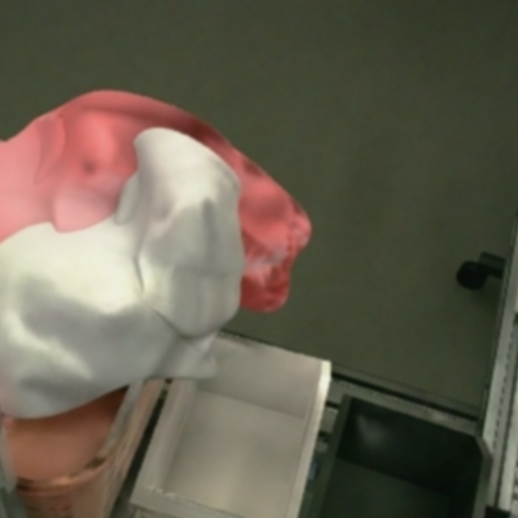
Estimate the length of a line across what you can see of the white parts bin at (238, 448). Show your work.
True size ≈ 11.4 cm
Edge pixels: (156, 426), (309, 467)
Size in the image = √((309 - 156)² + (467 - 426)²) = 158 px
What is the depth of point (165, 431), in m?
0.665
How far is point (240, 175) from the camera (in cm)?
65.1
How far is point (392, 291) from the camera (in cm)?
180.0
